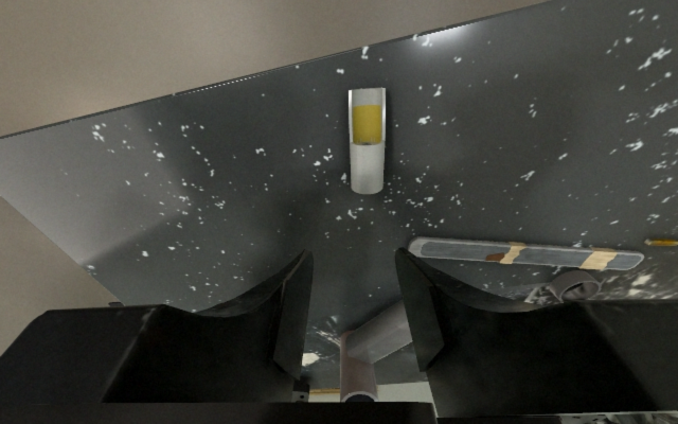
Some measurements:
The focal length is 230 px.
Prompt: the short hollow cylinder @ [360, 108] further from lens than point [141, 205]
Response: No.

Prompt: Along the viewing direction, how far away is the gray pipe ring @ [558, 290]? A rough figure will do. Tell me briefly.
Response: 0.21 metres, roughly.

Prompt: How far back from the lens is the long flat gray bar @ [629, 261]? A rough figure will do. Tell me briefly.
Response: The depth is 0.19 metres.

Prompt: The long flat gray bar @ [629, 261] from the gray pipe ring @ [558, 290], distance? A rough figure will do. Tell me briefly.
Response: approx 0.06 metres

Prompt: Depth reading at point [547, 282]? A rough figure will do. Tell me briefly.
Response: It's roughly 0.22 metres from the lens.

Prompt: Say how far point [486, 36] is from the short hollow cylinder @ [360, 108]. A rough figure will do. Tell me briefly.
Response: They're about 0.07 metres apart.

